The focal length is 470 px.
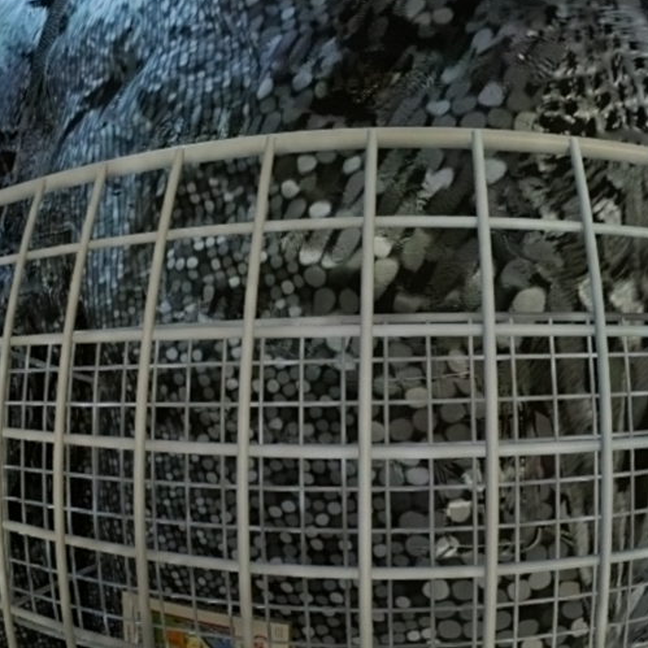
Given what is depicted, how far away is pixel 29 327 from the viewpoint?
20.70 inches

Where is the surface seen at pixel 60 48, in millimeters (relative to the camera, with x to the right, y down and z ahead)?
(-478, -476, 643)

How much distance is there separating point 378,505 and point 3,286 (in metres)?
0.53

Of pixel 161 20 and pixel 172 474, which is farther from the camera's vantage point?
pixel 161 20

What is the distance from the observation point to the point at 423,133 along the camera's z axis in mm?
113

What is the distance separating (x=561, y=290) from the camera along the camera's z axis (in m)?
0.42

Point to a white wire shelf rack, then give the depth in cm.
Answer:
(577,146), 10.5 cm

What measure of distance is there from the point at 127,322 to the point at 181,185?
0.17 metres

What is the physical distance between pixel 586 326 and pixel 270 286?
0.40m

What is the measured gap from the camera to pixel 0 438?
11.4 cm

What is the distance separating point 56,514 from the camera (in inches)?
4.09

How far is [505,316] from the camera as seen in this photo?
283mm

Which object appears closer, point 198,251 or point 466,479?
point 466,479

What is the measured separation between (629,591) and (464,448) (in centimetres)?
25.8

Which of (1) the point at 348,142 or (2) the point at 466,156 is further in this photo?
(2) the point at 466,156

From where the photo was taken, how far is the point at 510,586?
1.149 feet

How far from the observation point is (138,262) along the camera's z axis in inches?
20.03

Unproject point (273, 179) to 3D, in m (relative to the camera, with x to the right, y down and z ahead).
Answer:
(-0.059, -0.159, 0.507)
